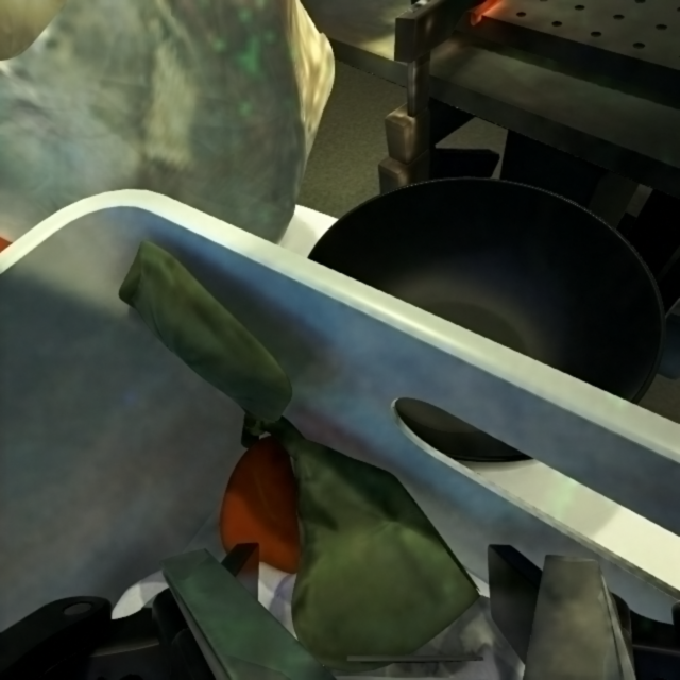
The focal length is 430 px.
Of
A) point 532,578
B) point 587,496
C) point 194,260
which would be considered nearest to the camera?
point 532,578

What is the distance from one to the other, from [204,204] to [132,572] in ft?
0.532

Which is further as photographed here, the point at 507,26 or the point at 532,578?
the point at 507,26

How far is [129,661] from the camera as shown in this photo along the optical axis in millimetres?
81

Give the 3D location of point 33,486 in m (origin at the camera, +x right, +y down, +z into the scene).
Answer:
(-0.100, 0.048, 0.141)

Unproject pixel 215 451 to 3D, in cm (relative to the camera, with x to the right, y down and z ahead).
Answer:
(-6.0, 5.4, 21.0)

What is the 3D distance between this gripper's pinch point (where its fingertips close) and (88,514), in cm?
10.7

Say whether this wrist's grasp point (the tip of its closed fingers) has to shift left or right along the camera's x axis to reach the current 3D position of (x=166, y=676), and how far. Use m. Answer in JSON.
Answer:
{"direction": "left", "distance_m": 0.043}

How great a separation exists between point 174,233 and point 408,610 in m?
0.124

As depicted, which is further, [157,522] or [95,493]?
[157,522]

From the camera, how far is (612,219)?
1.208 feet

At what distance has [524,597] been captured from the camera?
105mm

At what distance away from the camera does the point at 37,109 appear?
128 millimetres

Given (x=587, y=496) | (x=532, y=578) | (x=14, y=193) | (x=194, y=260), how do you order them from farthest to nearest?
1. (x=587, y=496)
2. (x=14, y=193)
3. (x=194, y=260)
4. (x=532, y=578)

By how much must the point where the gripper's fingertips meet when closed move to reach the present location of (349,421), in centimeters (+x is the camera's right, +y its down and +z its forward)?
(-0.7, -4.5, 1.0)

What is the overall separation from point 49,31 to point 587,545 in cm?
19.1

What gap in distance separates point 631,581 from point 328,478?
0.086 meters

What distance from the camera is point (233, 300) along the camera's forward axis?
13.1 centimetres

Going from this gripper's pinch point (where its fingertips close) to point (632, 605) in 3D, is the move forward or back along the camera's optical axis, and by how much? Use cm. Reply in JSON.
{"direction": "back", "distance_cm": 1.9}

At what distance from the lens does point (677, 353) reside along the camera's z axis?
9.67 inches

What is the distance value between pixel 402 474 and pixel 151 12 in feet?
0.519

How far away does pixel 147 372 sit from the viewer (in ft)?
0.531

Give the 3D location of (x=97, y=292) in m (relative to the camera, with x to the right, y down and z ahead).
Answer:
(-0.076, -0.015, 0.136)

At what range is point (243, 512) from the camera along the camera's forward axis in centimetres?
17.3

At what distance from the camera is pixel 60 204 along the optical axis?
154mm

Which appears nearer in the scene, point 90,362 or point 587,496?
point 90,362

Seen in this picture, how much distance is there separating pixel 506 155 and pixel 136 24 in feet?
1.016
